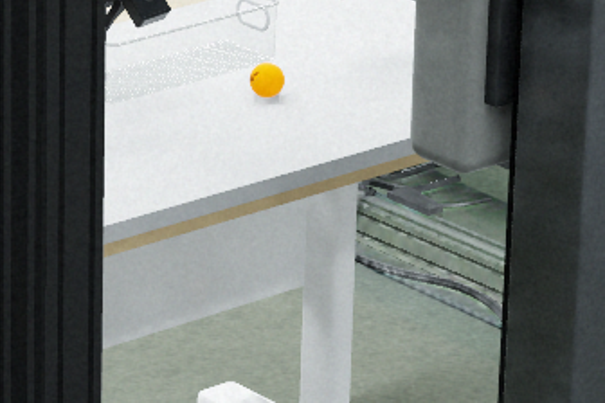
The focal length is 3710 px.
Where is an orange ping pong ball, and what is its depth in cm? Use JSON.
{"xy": [270, 76], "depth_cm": 420.9}
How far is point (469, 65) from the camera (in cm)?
375.0
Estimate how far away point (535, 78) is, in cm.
371.7
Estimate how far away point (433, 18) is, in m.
3.77
